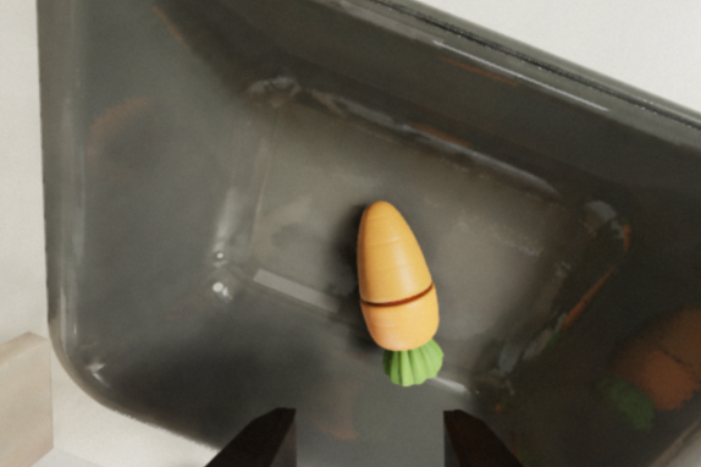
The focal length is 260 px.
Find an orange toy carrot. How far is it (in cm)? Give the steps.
Position in the image: (392, 256)
Opposite edges: (394, 206), (394, 304)
Size in the image = 304 − 206 = 98 px
Actual size ≈ 4.5 cm
Distance = focal length × actual size ÷ size in the image = 260 × 4.5 ÷ 98 = 11.9 cm
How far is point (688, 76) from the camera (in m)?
0.064
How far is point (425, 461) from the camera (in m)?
0.130
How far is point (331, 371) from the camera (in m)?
0.150
